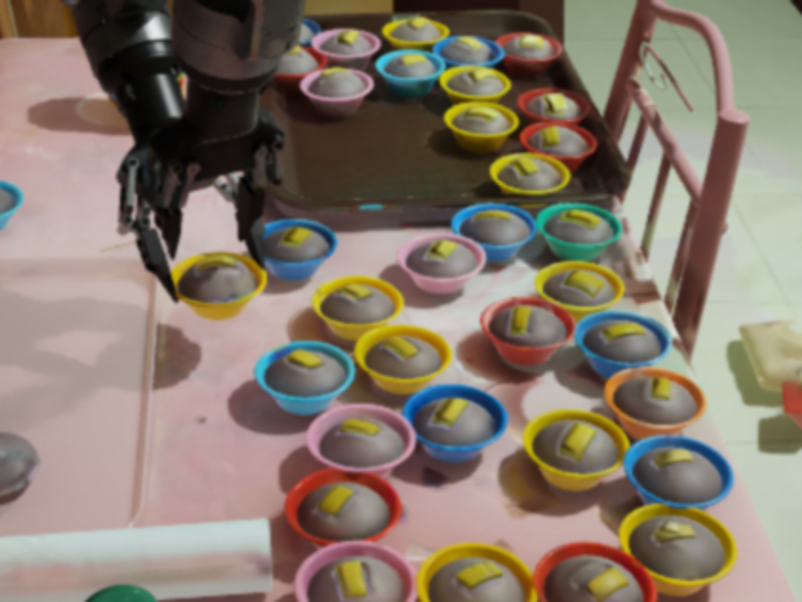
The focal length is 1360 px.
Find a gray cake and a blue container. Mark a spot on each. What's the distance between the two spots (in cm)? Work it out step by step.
Gray cake: at (229, 280), depth ≈ 105.0 cm
Blue container: at (681, 461), depth ≈ 94.8 cm
Offset in the image plane ≈ 35.0 cm
Depth offset = 105.0 − 94.8 = 10.2 cm
Total distance = √(offset in the image plane² + depth offset²) = √(35.0² + 10.2²) = 36.5 cm
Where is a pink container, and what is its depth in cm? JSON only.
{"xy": [448, 284], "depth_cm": 116.4}
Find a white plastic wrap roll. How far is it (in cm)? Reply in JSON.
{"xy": [8, 580], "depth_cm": 84.3}
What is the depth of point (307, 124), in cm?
143.3
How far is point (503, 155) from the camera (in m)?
1.386
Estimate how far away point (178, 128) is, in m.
0.926
